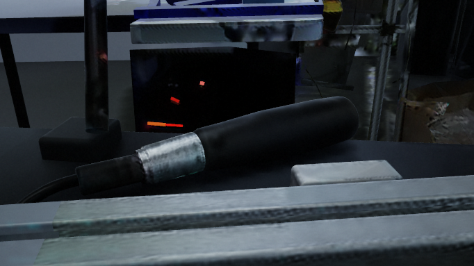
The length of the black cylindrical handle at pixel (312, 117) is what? 190 millimetres
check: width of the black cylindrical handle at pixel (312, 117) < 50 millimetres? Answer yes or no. yes
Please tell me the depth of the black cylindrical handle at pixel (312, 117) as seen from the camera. 290 millimetres
